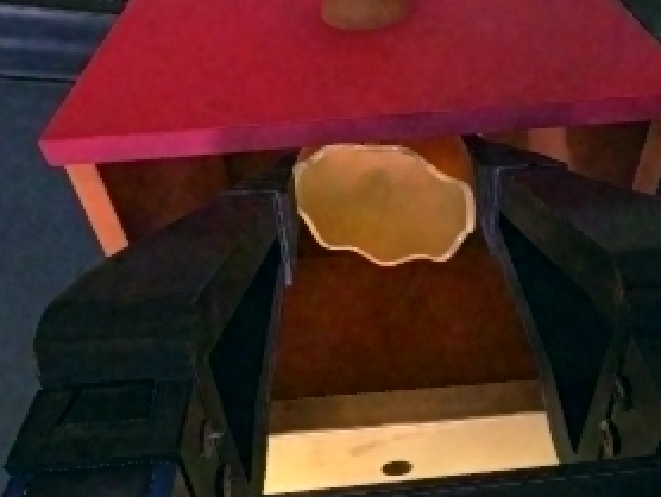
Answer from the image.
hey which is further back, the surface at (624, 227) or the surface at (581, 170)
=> the surface at (581, 170)
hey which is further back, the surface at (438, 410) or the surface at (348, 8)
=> the surface at (438, 410)
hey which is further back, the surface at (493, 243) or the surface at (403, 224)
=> the surface at (403, 224)
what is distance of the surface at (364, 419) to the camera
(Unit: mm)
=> approx. 153 mm
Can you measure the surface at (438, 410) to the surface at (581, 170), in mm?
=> approx. 69 mm
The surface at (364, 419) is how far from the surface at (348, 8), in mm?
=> approx. 96 mm
